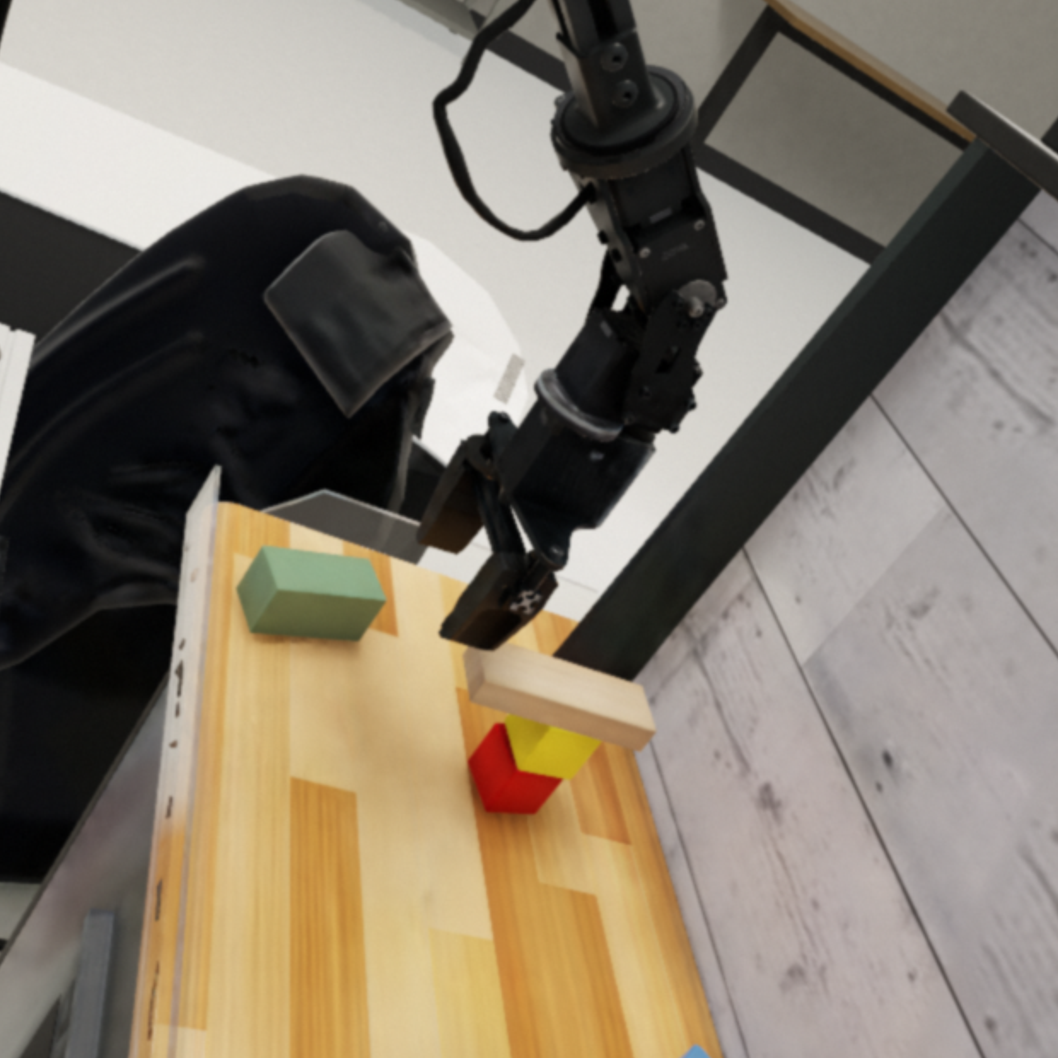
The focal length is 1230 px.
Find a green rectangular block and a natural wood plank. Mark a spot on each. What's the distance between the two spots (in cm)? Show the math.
Green rectangular block: at (343, 594), depth: about 57.9 cm
Natural wood plank: at (596, 715), depth: about 53.8 cm
Gap in the image plane: about 12.8 cm
Depth gap = 57.9 - 53.8 = 4.1 cm
Total distance = sqrt(gap in the image plane^2 + depth gap^2) = sqrt(12.8^2 + 4.1^2) = 13.4 cm
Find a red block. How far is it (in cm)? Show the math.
Pixel: (531, 790)
Edge pixels: (476, 749), (539, 808)
Size in pixels = sqrt((539 - 476)^2 + (808 - 749)^2) = 86 px
Real size: about 4.0 cm
Depth = focal length * real size / size in pixels = 1230 * 4.0 / 86 = 57.2 cm
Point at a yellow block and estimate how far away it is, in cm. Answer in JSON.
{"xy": [562, 761], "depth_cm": 55.2}
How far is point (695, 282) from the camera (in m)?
0.450
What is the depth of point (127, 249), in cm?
88.8
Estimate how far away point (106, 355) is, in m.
0.693
